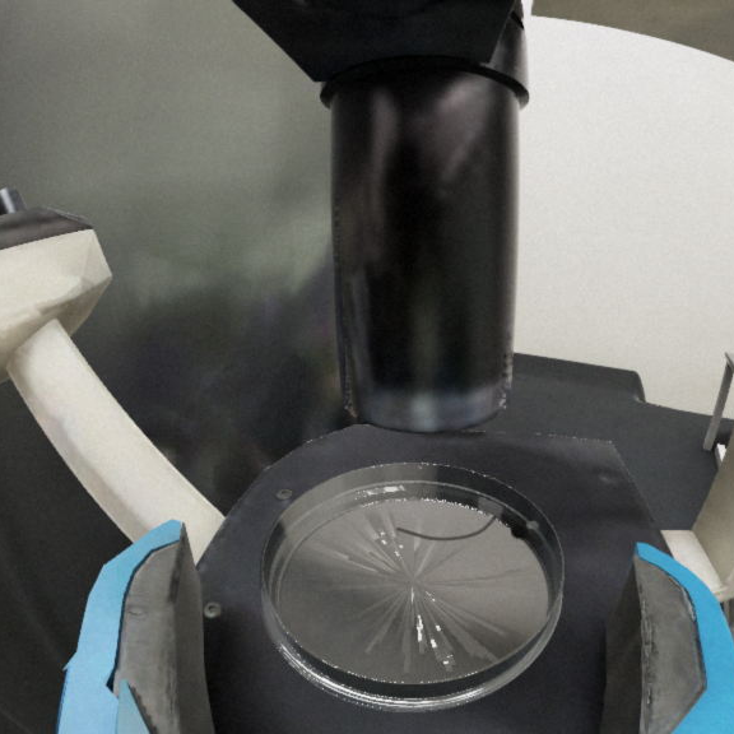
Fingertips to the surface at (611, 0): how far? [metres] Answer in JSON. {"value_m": 0.168}
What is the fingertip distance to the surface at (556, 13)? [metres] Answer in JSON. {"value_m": 0.167}
